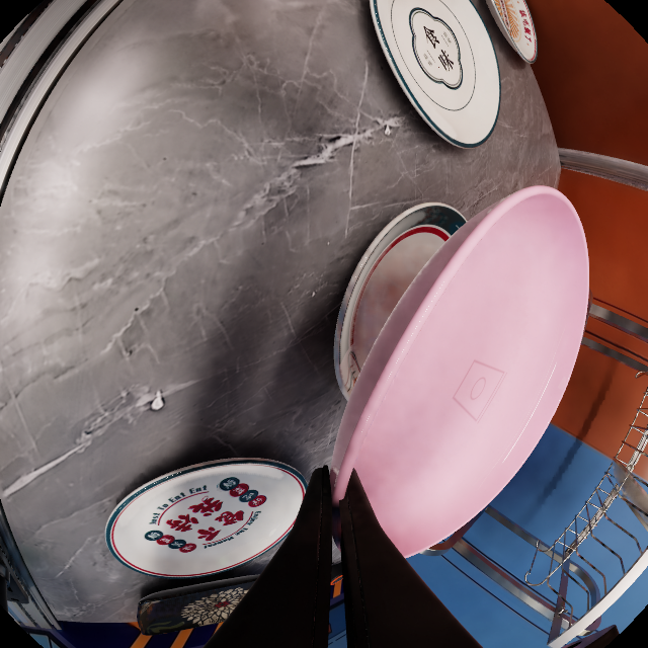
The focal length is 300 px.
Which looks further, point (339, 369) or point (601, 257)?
point (601, 257)

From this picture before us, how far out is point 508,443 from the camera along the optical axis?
17.5 cm

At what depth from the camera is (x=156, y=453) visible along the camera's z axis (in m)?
0.172

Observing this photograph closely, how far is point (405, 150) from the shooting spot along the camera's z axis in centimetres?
20.2

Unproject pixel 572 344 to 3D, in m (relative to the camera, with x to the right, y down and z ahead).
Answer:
(0.172, 0.014, 0.153)

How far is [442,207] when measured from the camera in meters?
0.211

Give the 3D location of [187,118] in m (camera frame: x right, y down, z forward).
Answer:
(-0.070, -0.105, 0.115)

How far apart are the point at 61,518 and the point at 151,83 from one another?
0.309 metres

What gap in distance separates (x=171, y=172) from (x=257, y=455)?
218mm

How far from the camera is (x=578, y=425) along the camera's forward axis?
405mm

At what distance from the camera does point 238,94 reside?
123 mm

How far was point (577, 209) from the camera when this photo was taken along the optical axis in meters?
0.480

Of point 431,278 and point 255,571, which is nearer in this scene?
point 431,278

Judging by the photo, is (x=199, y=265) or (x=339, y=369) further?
(x=339, y=369)

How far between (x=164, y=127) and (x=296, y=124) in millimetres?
77

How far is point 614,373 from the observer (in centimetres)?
37.4

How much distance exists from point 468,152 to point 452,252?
10.82 inches
